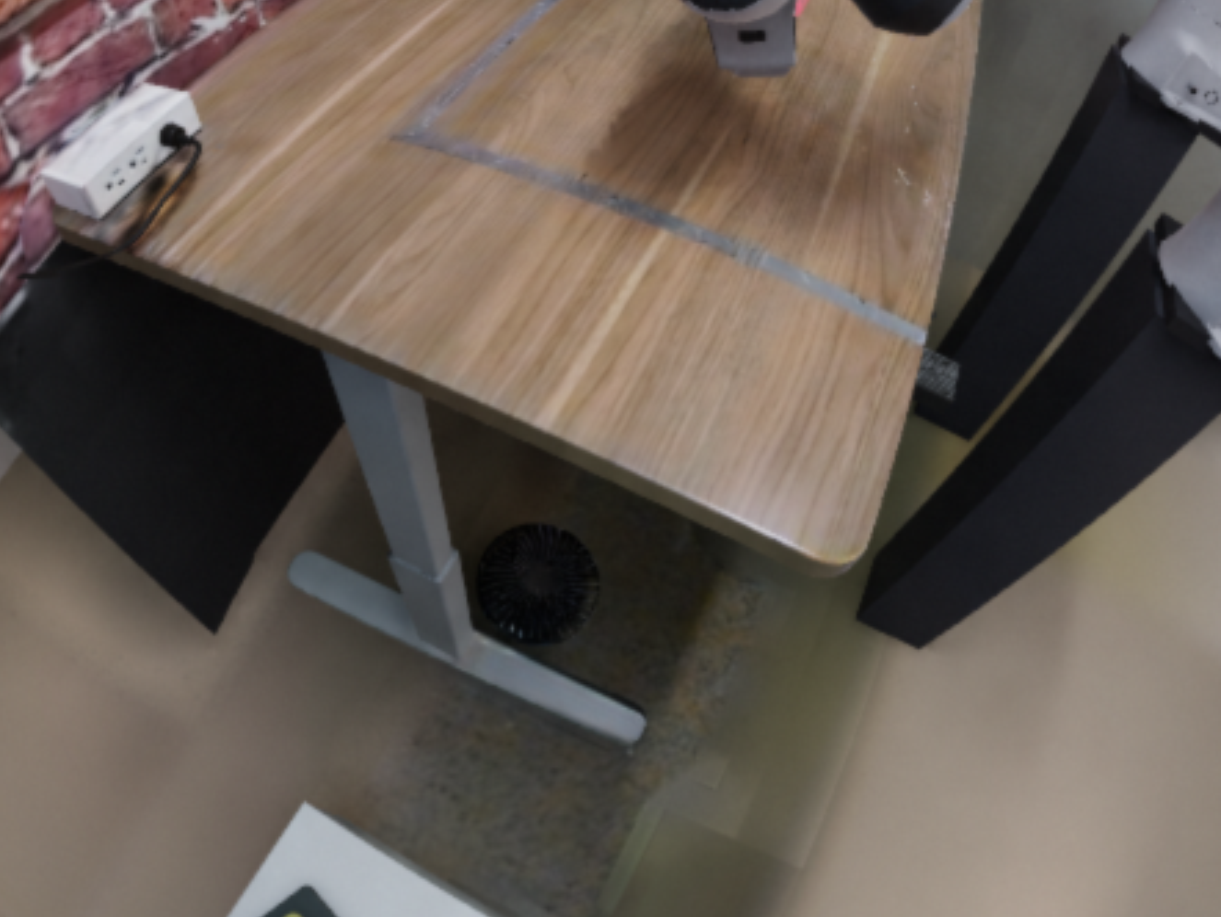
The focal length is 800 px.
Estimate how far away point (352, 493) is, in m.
1.479
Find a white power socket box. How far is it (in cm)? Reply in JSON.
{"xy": [120, 150], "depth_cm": 59.8}
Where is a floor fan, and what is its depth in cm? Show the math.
Position in the image: (551, 592)
Edge pixels: (494, 541), (582, 629)
Size in the image = √((582 − 494)² + (629 − 541)²) = 124 px
Actual size ≈ 20.5 cm
Depth = focal length × actual size ÷ size in the image = 800 × 20.5 ÷ 124 = 132.3 cm
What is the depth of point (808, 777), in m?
1.219
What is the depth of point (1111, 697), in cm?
123.1
